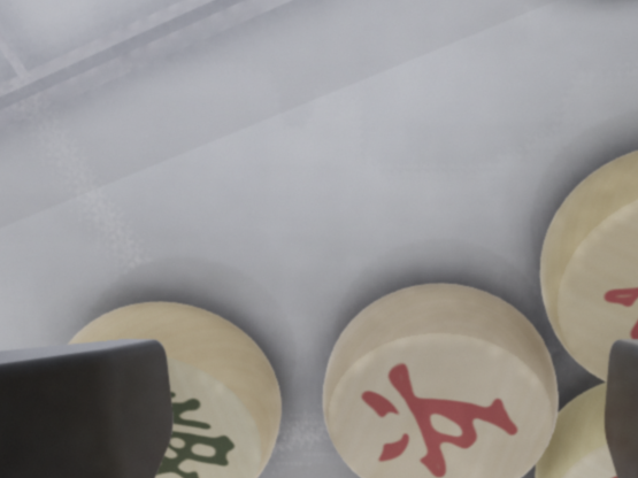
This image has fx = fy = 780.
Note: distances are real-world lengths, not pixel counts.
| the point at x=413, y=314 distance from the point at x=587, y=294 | 2.5 centimetres. |
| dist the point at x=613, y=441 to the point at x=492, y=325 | 3.8 centimetres. |
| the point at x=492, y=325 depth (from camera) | 10.9 centimetres. |
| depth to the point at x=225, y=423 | 12.0 centimetres. |
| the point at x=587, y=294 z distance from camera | 10.1 centimetres. |
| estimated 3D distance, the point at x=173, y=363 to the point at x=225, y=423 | 1.3 centimetres. |
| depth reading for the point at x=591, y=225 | 9.7 centimetres. |
